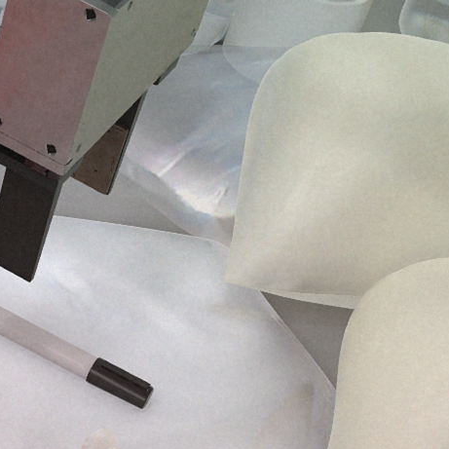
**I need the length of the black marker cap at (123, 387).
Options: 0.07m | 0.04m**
0.04m

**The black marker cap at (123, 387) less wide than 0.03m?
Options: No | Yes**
Yes

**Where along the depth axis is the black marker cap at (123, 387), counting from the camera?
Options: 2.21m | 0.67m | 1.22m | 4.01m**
0.67m

